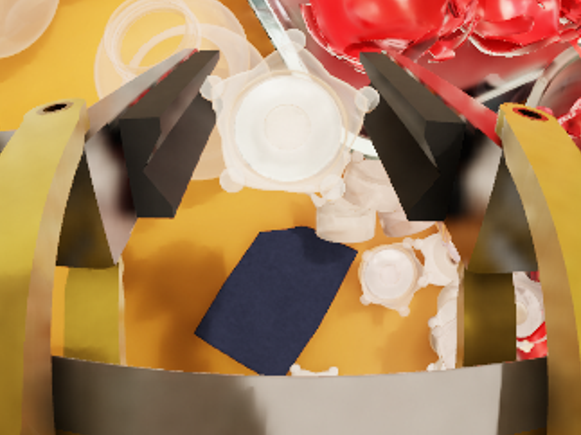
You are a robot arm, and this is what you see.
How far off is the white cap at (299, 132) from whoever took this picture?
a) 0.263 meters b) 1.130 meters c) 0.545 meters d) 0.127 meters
d
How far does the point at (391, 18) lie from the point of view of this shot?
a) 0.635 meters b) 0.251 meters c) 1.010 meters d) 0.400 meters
b
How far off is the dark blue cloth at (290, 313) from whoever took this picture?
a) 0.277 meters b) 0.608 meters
a
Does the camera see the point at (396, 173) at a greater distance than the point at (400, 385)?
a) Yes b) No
a
